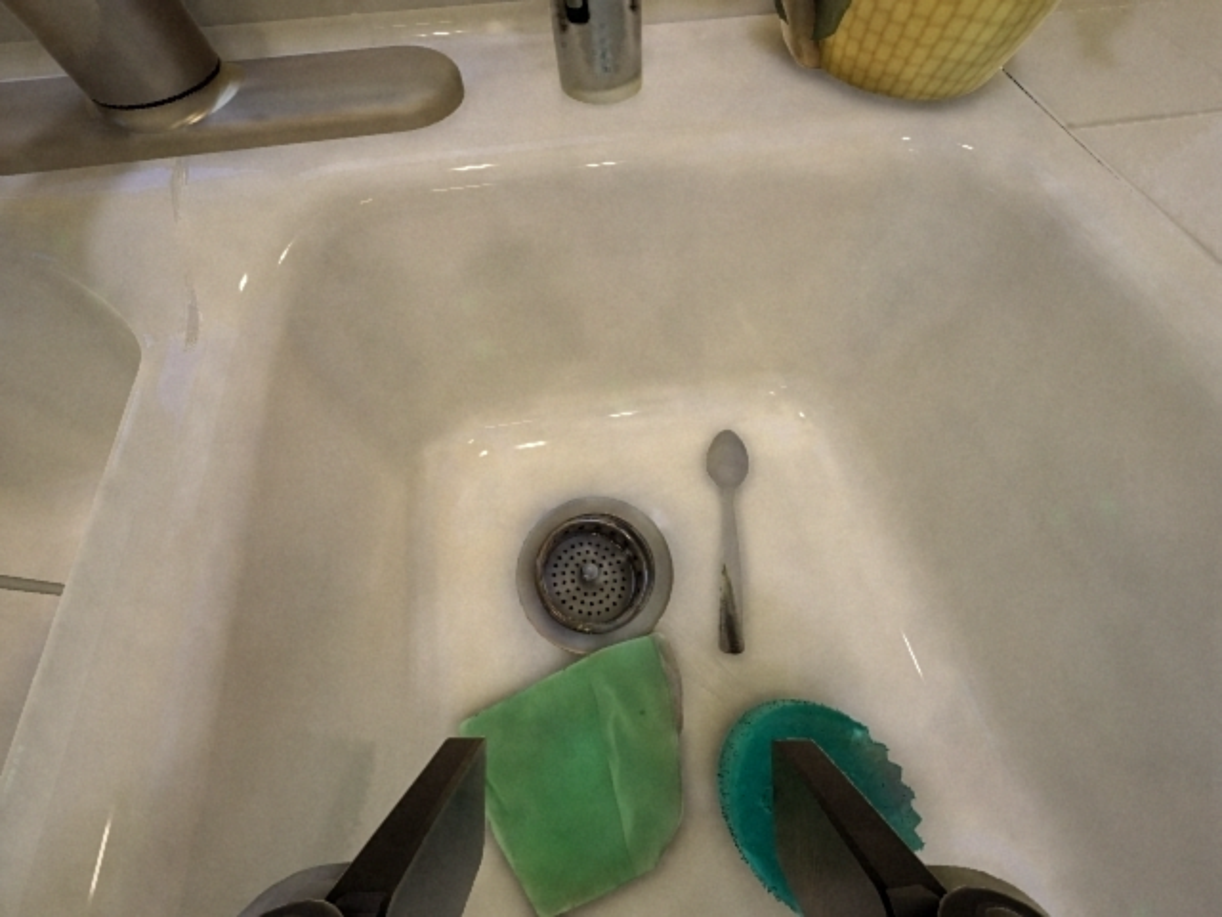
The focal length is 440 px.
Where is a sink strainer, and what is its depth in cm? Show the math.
Pixel: (587, 574)
Edges: (534, 575), (648, 575)
Size in the image = 648 − 534 = 114 px
True size ≈ 8.5 cm
Distance from the camera = focal length × true size ÷ size in the image = 440 × 8.5 ÷ 114 = 32.8 cm
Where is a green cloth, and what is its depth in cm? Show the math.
Pixel: (577, 761)
Edges: (490, 828), (681, 732)
Size in the image = √((681 − 490)² + (828 − 732)²) = 214 px
True size ≈ 12.2 cm
Distance from the camera = focal length × true size ÷ size in the image = 440 × 12.2 ÷ 214 = 25.1 cm
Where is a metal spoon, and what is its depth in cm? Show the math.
Pixel: (736, 463)
Edges: (727, 430), (727, 652)
Size in the image = 652 − 430 = 222 px
True size ≈ 16.9 cm
Distance from the camera = focal length × true size ÷ size in the image = 440 × 16.9 ÷ 222 = 33.5 cm
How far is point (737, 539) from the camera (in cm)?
32.5
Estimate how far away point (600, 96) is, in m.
0.22
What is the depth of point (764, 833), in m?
0.22
